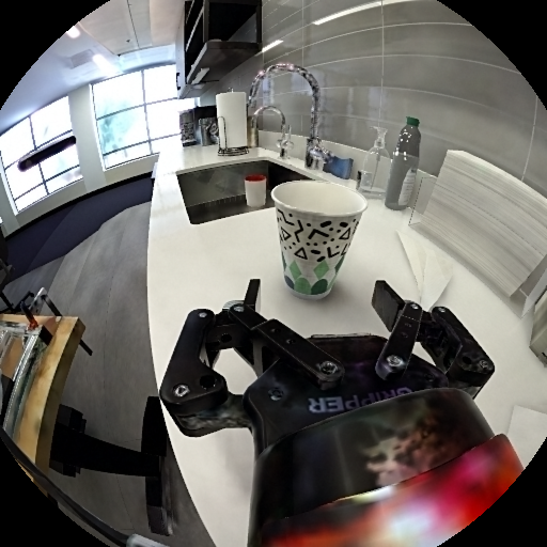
Operator: Estimate how far the dish soap bottle at (402, 165) sits to the left or right of the gripper tips. Reply in plain English.
Robot: The lateral shift required before the jaws line up with the dish soap bottle at (402, 165) is 237 millimetres right.
Operator: I'm aiming for the white napkin at (430, 286): left or right from here? Reply in plain English.
Robot: In this image, the white napkin at (430, 286) sits on the gripper's right.
Operator: What's the planar correction from the current tool axis to the clear towel holder at (442, 212)? Reply in plain English.
Robot: The gripper is lined up with the clear towel holder at (442, 212) once it moves 271 millimetres right and 55 millimetres up.
Operator: Find the distance between the patterned paper cup at (305, 207) and the camera. Reply in plain English.
Robot: Relative to the camera, the patterned paper cup at (305, 207) sits at a depth of 239 millimetres.
Operator: Is the separation between pixel (482, 208) and the tool tip below 700 millimetres?
Robot: yes
Operator: In the wrist cam view, is the white napkin at (430, 286) up or down from where the gripper points, and by how much? Reply in plain English.
Robot: Relative to where the jaws point in the wrist view, the white napkin at (430, 286) is 41 millimetres down.
